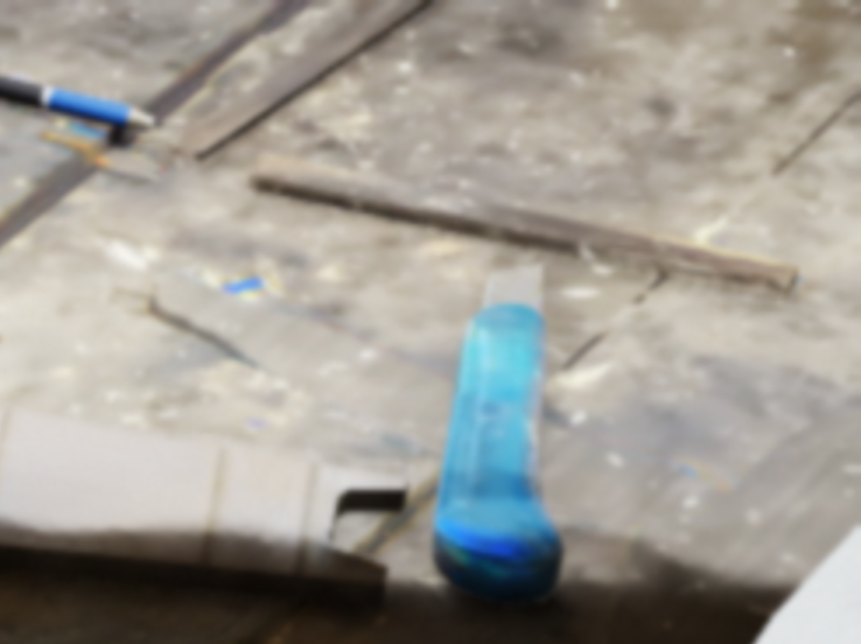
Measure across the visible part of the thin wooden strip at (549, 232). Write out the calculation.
Real size ≈ 17.4 cm
Edges: (252, 170), (793, 283)
Size in the image = √((793 − 252)² + (283 − 170)²) = 553 px
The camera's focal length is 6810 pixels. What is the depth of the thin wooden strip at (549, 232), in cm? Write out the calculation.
Distance from the camera = focal length × real size ÷ size in the image = 6810 × 17.4 ÷ 553 = 214.3 cm
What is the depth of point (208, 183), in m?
2.159
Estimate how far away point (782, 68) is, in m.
2.252
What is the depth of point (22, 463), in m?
1.986
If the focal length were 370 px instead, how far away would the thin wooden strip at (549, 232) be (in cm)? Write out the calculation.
Distance from the camera = focal length × real size ÷ size in the image = 370 × 17.4 ÷ 553 = 11.6 cm
